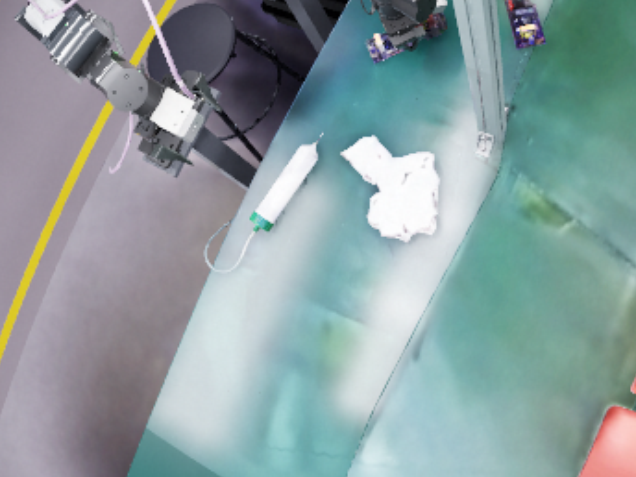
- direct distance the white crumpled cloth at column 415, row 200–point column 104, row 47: 61.0cm
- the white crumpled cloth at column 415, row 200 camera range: 112.4cm
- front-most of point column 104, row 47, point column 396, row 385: point column 104, row 47
